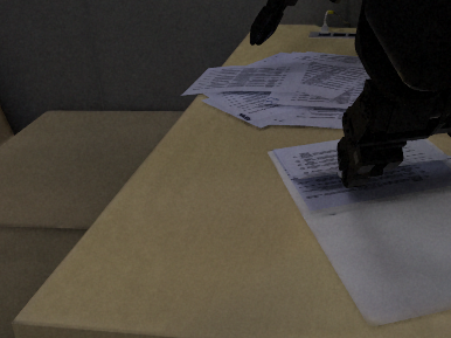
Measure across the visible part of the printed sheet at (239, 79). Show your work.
Physical span: about 26.5 cm
Opposite edges: (195, 81), (302, 77)
Span in pixels = sqrt((302 - 195)^2 + (81 - 77)^2) = 107 px
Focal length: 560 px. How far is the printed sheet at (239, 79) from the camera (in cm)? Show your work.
Depth = focal length * physical span / span in pixels = 560 * 26.5 / 107 = 138.7 cm
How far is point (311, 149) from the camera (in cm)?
99.6
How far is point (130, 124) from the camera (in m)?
1.963
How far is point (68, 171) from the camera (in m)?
1.656
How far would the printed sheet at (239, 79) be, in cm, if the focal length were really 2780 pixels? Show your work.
Depth = focal length * physical span / span in pixels = 2780 * 26.5 / 107 = 688.5 cm
